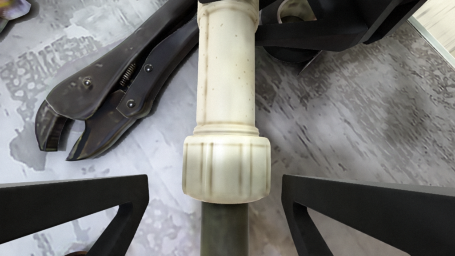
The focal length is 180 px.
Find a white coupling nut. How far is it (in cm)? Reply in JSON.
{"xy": [239, 169], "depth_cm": 6.4}
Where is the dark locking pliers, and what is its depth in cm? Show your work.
Position in the image: (171, 34)
Endpoints: (103, 55), (148, 113)
Size in the image = sqrt((148 - 103)^2 + (113 - 55)^2) = 73 px
Real size ≈ 5.7 cm
Depth = focal length * real size / size in the image = 180 * 5.7 / 73 = 14.1 cm
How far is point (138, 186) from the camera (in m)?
0.076
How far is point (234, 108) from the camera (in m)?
0.072
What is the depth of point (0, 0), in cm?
14.5
